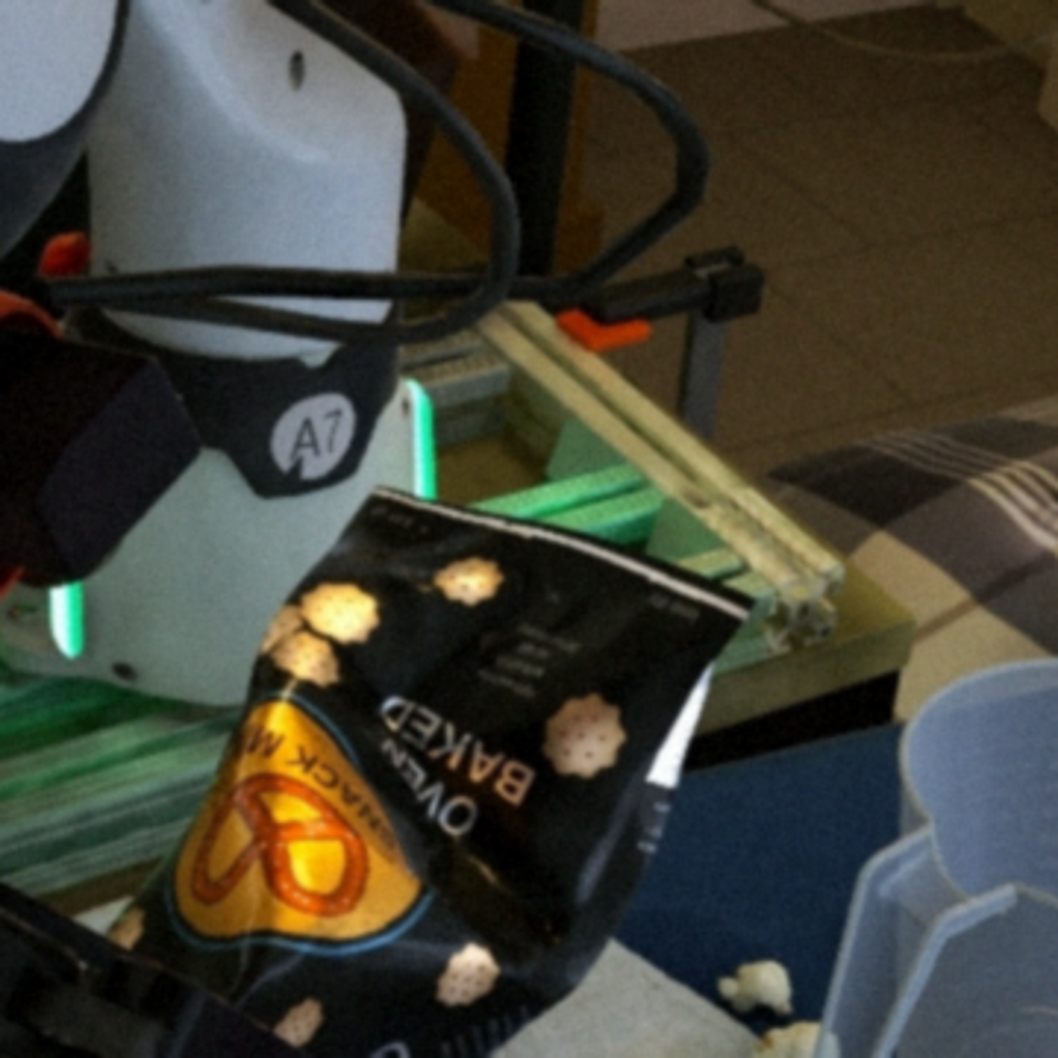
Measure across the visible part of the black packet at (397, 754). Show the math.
True span ~ 9.7 cm
Edges: (249, 675), (640, 884)
Span in pixels = sqrt((640 - 249)**2 + (884 - 675)**2) = 443 px
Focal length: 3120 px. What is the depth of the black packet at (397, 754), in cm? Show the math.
Depth = focal length * true span / span in pixels = 3120 * 9.7 / 443 = 68.3 cm
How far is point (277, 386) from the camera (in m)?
1.105
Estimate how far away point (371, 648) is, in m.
0.702
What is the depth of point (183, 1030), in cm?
54.0
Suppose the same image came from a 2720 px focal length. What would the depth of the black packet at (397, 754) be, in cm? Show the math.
Depth = focal length * true span / span in pixels = 2720 * 9.7 / 443 = 59.6 cm
